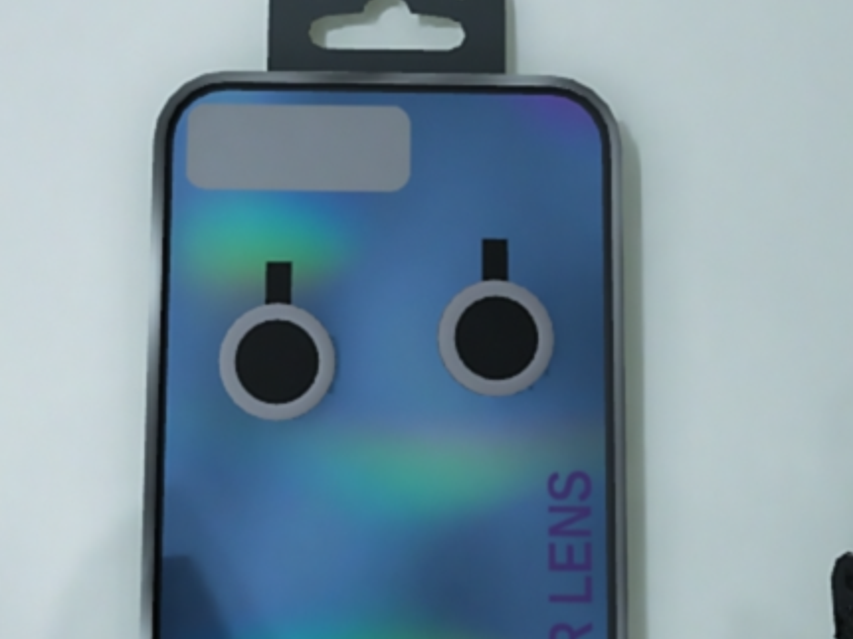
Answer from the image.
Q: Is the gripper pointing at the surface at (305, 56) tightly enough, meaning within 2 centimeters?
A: no
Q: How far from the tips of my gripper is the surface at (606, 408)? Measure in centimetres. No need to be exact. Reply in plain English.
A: About 3 centimeters straight-line.
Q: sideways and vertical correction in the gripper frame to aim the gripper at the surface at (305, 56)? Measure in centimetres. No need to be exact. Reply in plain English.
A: It's 1 centimeter to the left and 3 centimeters up.
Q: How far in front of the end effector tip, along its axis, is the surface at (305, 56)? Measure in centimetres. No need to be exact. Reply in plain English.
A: Something like 4 centimeters.
